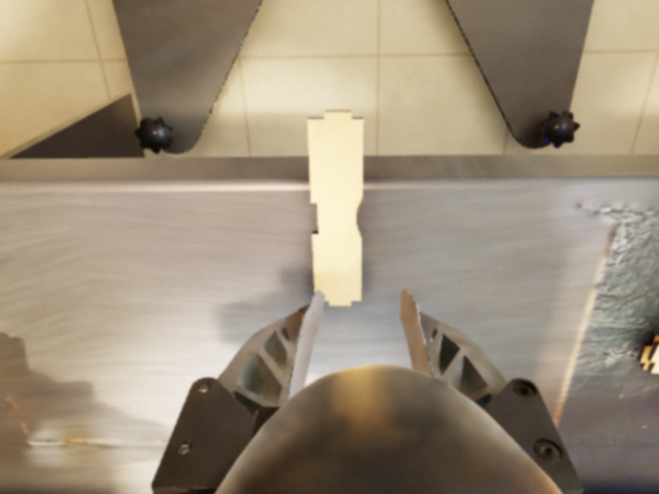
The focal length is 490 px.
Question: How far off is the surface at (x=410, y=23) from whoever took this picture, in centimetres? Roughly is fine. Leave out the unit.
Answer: 86

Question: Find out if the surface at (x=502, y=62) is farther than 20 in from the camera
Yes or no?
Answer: yes

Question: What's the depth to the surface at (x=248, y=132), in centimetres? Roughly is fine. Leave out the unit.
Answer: 96

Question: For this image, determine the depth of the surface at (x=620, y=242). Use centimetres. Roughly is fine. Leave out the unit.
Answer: 21

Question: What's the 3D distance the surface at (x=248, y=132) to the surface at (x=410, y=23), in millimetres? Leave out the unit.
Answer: 359

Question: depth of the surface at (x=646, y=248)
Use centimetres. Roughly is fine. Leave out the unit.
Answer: 22

